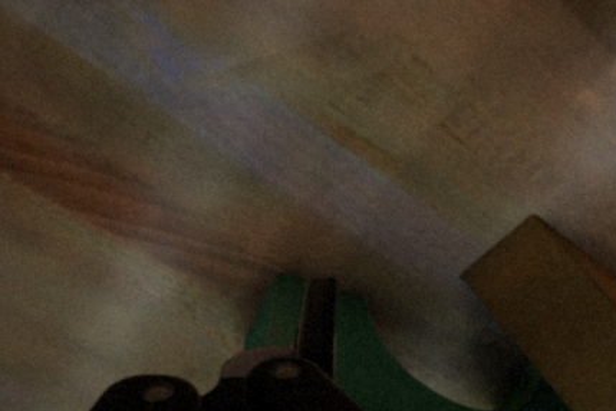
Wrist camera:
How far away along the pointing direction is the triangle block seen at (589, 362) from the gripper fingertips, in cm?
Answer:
7.8
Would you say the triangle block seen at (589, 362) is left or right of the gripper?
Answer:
right
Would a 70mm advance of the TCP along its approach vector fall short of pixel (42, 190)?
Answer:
yep
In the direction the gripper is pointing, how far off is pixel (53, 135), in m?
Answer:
0.086
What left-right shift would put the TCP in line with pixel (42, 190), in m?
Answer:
0.138 to the left
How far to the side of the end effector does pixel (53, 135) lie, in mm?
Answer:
129 to the left
